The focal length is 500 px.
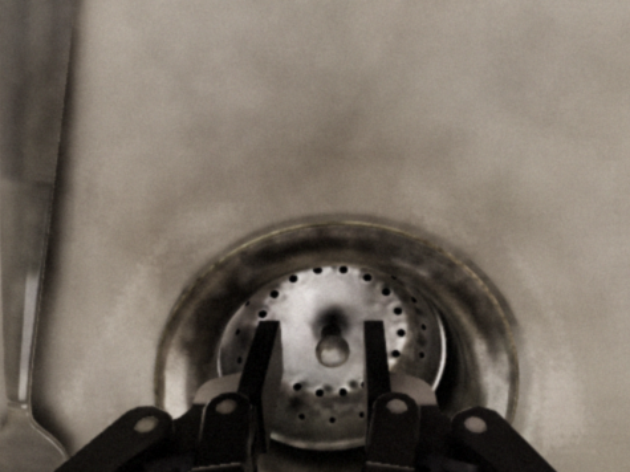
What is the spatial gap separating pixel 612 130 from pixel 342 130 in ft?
0.24

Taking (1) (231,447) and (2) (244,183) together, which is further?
(2) (244,183)

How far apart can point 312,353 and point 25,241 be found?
0.341 ft

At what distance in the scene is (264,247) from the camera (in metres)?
0.14

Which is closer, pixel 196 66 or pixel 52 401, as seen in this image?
pixel 196 66

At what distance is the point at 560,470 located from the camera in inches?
6.26

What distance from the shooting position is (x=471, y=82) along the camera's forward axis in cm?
13.0

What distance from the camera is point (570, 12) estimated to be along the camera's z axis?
0.12 meters

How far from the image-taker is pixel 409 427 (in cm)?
11.7

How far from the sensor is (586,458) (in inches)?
6.18

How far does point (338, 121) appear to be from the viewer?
135 millimetres

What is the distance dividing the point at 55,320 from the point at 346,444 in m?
0.11

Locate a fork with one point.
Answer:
[36,93]

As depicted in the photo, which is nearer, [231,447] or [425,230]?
[231,447]

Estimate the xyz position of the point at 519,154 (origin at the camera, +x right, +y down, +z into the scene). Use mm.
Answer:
(56, -23, 134)

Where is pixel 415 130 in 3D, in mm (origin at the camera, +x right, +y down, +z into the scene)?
(28, -29, 134)

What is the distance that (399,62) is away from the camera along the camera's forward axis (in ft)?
0.42

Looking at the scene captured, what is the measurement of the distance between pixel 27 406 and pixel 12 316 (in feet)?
0.10
